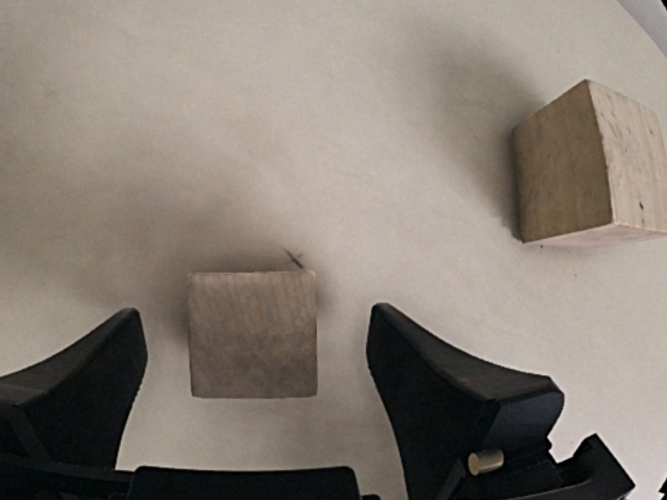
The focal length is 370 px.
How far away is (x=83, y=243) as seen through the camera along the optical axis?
0.132m

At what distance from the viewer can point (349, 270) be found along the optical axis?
5.99 inches

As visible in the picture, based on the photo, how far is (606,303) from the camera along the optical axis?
180 mm

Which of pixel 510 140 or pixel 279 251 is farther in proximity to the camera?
pixel 510 140

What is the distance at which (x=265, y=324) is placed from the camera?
0.340 feet

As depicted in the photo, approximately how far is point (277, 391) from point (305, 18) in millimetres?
170

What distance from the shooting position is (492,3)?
18.9 cm

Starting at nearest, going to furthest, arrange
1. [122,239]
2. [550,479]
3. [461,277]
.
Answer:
1. [550,479]
2. [122,239]
3. [461,277]

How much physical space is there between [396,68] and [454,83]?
3.3 cm

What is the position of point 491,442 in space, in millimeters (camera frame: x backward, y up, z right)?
(-63, -38, 33)

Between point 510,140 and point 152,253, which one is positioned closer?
point 152,253

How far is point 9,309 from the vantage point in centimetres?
12.1

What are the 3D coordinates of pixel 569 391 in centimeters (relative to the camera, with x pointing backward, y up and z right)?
(-16.9, -7.8, 13.5)

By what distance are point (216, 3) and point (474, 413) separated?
0.666 ft

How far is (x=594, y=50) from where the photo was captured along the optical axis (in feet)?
0.677

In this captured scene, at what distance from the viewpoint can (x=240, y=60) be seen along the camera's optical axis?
15.3 centimetres

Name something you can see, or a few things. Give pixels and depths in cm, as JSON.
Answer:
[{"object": "wooden cube", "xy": [575, 187], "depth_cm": 13.0}]

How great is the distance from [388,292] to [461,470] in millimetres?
94
